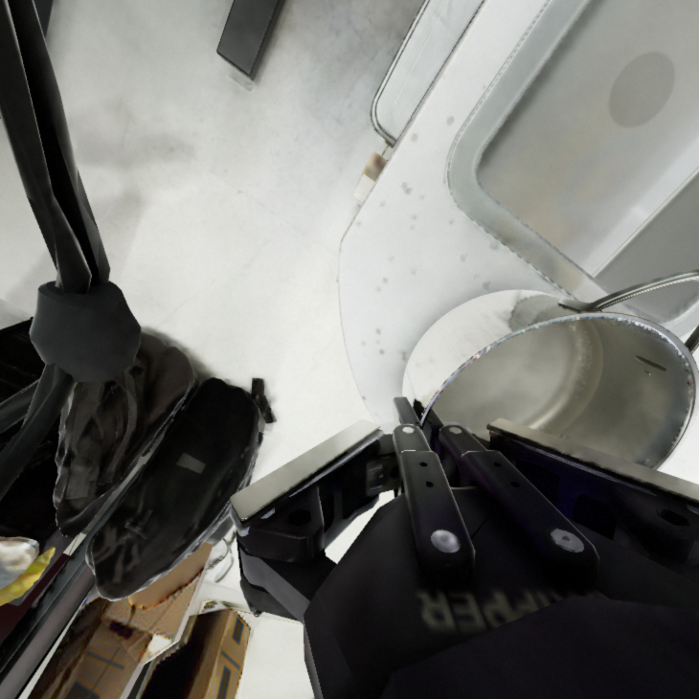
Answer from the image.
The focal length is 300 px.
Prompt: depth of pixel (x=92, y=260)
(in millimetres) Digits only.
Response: 59

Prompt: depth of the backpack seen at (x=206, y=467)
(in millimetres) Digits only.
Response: 716

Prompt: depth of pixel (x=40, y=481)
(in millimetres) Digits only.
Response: 565

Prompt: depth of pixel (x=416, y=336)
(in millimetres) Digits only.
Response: 190

